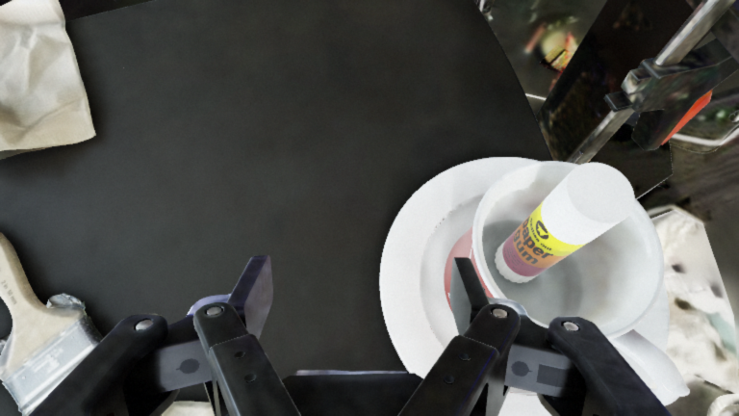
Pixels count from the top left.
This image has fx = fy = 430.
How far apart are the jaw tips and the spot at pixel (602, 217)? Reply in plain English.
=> I'd put it at 10.7 centimeters.
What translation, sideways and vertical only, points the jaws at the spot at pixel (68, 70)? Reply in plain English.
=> The offset is 25.0 centimeters left and 7.1 centimeters up.
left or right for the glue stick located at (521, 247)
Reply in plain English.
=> Right, I think.
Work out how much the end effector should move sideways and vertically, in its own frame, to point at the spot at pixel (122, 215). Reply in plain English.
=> The sideways and vertical offset from the gripper's axis to the spot at pixel (122, 215) is 18.1 centimeters left and 2.8 centimeters down.
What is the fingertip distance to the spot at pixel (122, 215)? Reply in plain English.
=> The spot at pixel (122, 215) is 22.9 centimeters away.
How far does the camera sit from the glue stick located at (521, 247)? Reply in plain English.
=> That's 25.0 centimeters.
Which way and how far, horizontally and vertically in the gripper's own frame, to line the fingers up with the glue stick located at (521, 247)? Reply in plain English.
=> To center the glue stick located at (521, 247) on the tool axis, the gripper moves 9.2 centimeters right and 2.0 centimeters down.
